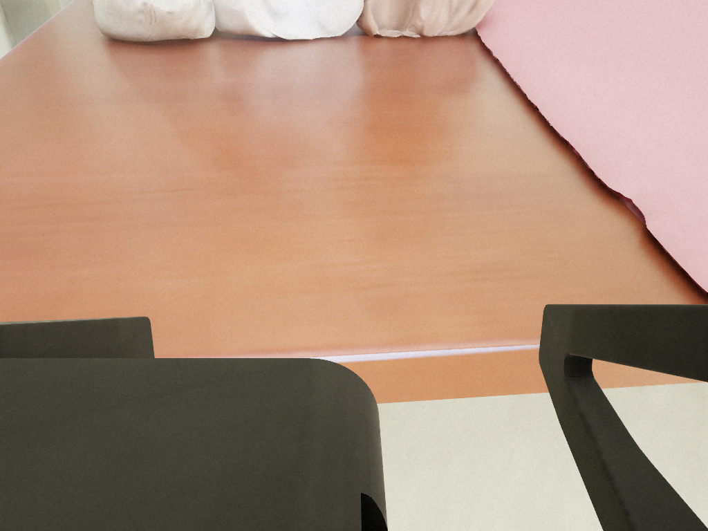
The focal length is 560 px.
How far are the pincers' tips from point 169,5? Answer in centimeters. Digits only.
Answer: 41.9
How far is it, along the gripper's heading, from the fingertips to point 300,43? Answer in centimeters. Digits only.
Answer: 41.1
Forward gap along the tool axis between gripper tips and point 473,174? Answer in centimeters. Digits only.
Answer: 19.6
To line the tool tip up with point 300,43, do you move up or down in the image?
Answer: up
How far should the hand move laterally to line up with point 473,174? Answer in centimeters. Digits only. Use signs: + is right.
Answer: 6.9
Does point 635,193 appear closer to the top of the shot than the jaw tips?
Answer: yes
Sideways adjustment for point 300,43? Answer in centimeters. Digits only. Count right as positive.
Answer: -4.5
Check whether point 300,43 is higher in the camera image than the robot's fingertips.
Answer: yes
